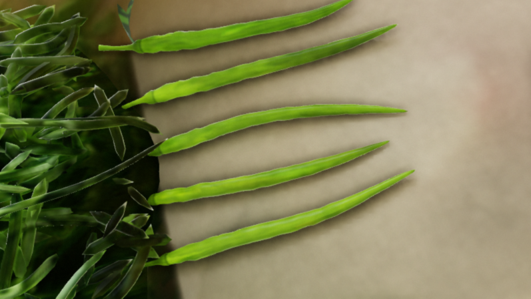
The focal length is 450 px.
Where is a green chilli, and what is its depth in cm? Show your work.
Location: (191, 43)
Edges: (130, 50), (338, 9)
Size in the image = √((338 - 130)² + (50 - 9)²) = 212 px
Actual size ≈ 23.7 cm
Depth = focal length · actual size / size in the image = 450 · 23.7 / 212 = 50.3 cm
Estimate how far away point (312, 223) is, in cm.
44.0
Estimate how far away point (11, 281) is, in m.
0.397
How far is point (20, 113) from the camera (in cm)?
45.4
